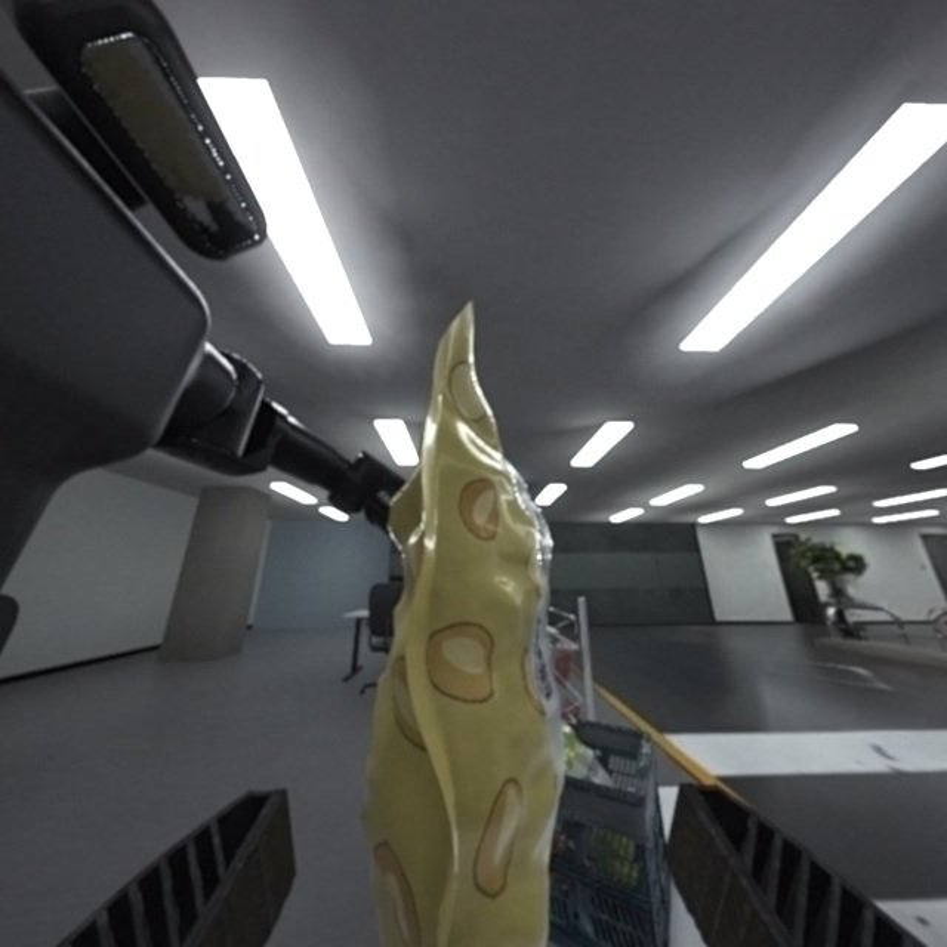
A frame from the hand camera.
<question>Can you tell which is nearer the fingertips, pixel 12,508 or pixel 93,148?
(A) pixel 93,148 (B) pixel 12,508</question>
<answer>B</answer>
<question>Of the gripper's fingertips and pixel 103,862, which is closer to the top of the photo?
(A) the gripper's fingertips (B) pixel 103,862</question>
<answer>A</answer>
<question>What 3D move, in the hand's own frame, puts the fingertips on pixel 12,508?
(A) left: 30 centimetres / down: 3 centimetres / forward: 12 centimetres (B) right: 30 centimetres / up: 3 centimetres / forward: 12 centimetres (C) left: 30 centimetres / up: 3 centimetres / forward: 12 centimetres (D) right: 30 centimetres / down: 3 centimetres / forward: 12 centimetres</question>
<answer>C</answer>
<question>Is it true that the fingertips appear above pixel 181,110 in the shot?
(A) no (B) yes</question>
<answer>A</answer>
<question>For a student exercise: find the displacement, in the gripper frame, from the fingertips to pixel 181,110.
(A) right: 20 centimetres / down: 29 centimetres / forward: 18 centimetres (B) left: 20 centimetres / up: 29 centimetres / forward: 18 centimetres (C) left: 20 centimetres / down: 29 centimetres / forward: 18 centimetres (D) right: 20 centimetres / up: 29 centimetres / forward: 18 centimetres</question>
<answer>B</answer>
